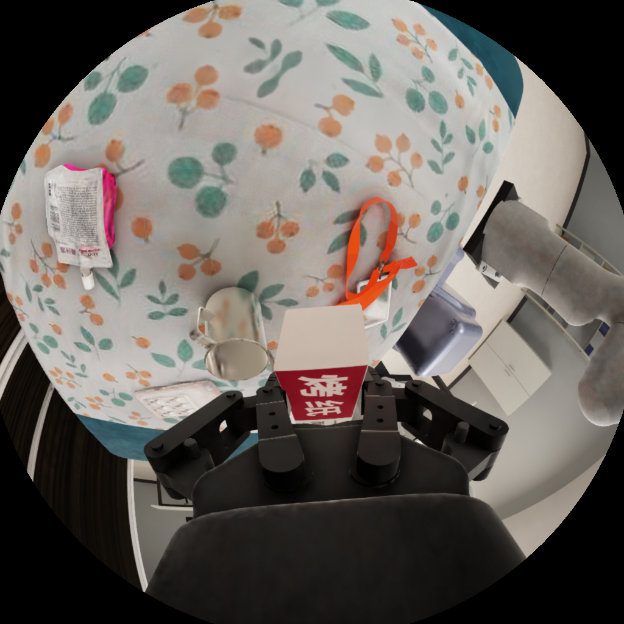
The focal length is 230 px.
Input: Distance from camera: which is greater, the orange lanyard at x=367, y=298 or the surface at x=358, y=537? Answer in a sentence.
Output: The orange lanyard at x=367, y=298 lies farther out.
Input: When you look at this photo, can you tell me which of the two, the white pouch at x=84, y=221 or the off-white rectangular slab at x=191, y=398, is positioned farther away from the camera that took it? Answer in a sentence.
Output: The farther one is the off-white rectangular slab.
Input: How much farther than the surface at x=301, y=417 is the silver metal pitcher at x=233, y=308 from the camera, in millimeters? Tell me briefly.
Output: 78 mm.
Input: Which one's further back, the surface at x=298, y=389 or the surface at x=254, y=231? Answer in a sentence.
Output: The surface at x=254, y=231 is the farther one.
